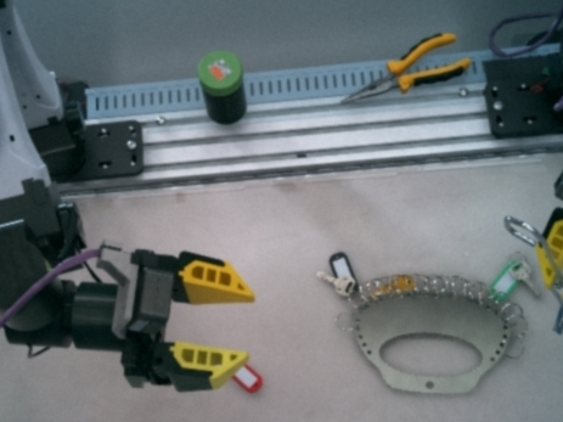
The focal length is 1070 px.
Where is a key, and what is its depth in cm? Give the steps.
Location: (342, 269)
Opposite edges: (329, 263), (357, 286)
Size in the image = √((357 - 329)² + (286 - 263)²) = 36 px
Actual size ≈ 4.3 cm
Depth = focal length · actual size / size in the image = 1070 · 4.3 / 36 = 127.8 cm
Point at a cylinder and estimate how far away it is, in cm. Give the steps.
Location: (220, 102)
Opposite edges: (201, 90), (244, 85)
Size in the image = √((244 - 201)² + (90 - 85)²) = 43 px
Actual size ≈ 4.9 cm
Depth = focal length · actual size / size in the image = 1070 · 4.9 / 43 = 121.9 cm
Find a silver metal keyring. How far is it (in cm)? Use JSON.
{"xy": [462, 321], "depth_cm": 116.1}
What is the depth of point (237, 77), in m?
1.21
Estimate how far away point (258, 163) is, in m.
1.26
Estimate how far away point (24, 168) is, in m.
0.88
